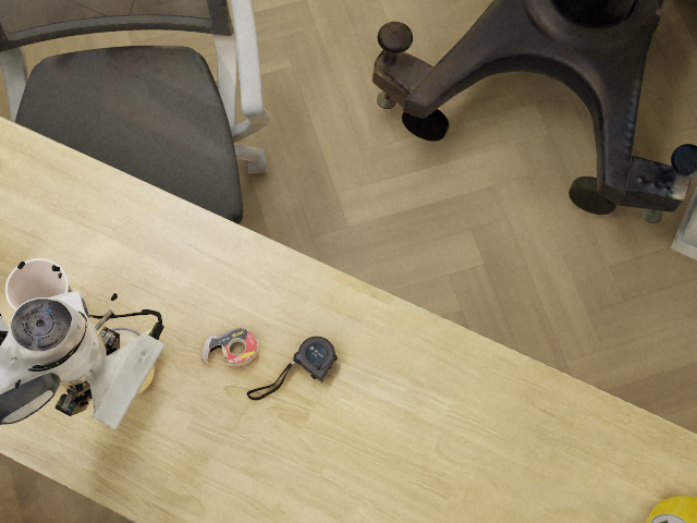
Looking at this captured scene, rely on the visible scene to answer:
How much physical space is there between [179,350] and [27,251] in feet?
1.042

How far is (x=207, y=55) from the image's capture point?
2706 mm

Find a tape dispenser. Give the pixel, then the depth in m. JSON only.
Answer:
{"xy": [241, 333], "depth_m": 1.703}

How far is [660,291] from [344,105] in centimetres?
90.9

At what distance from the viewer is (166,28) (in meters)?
2.162

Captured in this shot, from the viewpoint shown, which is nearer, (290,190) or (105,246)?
(105,246)

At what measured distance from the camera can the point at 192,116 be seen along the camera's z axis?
2121 mm

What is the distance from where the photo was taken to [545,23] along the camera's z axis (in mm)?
2452

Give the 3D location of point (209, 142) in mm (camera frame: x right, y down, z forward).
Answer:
(-280, -241, 2099)

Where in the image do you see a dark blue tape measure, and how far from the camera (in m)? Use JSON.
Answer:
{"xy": [318, 354], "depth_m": 1.677}

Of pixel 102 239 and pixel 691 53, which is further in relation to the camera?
pixel 691 53

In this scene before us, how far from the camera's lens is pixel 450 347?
5.657 ft

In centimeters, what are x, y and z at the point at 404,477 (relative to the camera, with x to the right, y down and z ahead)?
(8.9, 34.2, 164.2)

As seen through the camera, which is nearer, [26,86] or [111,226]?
[111,226]

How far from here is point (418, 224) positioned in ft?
8.344

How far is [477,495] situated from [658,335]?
39.16 inches

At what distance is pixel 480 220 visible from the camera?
255.2 centimetres

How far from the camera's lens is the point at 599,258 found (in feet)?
8.280

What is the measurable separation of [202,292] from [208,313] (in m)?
0.039
